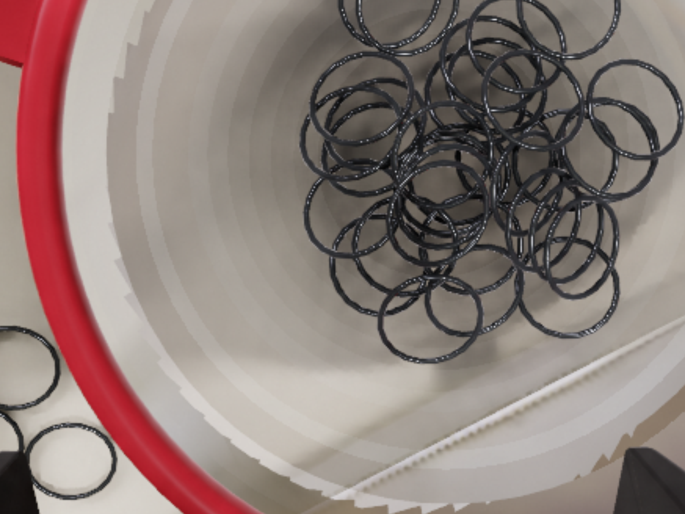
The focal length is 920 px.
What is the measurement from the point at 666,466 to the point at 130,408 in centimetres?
6.9

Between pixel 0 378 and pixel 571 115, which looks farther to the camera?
pixel 0 378

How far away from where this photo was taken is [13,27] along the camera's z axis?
0.389 feet

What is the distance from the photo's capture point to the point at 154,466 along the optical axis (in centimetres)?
12.7

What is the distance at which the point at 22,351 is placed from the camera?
0.182 meters

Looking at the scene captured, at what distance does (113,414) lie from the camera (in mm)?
126

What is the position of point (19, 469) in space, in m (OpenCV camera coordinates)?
(-0.037, 0.025, 0.106)

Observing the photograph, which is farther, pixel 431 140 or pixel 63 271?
pixel 431 140

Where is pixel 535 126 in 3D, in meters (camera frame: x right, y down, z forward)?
(0.035, -0.024, 0.167)

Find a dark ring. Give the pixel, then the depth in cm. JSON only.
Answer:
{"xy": [645, 182], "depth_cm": 16.2}

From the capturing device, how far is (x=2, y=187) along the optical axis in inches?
6.64

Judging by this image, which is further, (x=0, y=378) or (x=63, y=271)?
(x=0, y=378)

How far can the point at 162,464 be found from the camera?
128 mm

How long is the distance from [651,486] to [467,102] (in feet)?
0.262

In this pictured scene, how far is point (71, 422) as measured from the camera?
0.190 metres

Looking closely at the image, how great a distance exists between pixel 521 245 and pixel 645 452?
0.216 feet

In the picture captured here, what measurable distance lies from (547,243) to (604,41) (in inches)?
1.47

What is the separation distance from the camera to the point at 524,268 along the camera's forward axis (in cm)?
16.2
